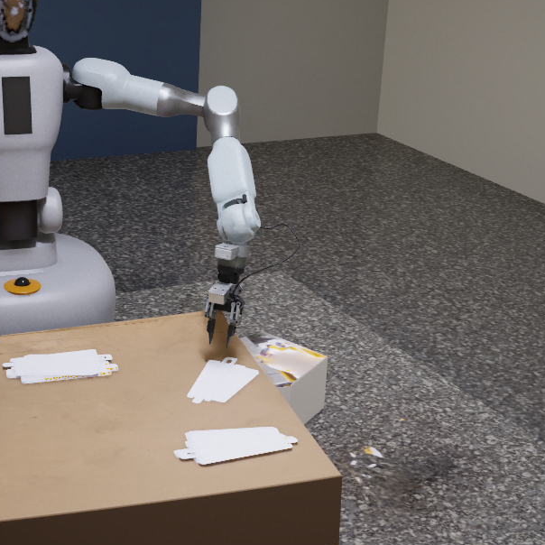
Question: Depth estimate for the carton blank located at 45,365, please. Report lengths in cm. A rough figure will do.
Answer: about 291 cm

Question: Depth estimate for the spot at 503,414, please. Report lengths in cm. A rough figure will do.
Answer: about 326 cm

Question: How far back from the lens is the spot at 207,124? Report lengths in cm. A rough figure will do.
Answer: about 306 cm

